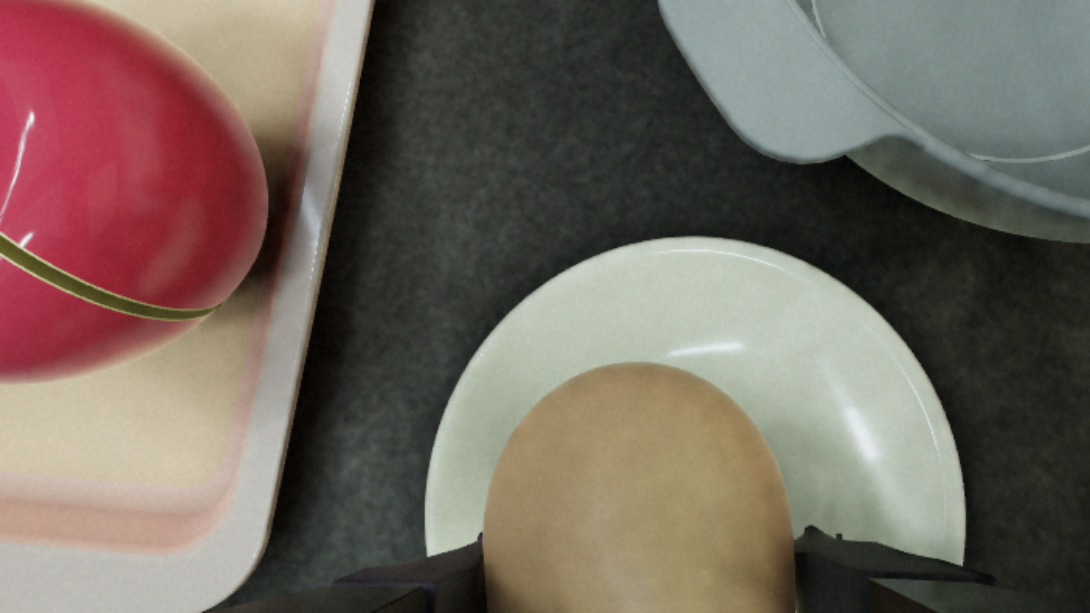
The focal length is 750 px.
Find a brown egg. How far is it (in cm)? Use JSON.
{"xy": [647, 457], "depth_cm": 8.9}
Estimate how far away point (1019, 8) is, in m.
0.158
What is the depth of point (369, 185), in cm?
16.0
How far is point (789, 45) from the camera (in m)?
0.104
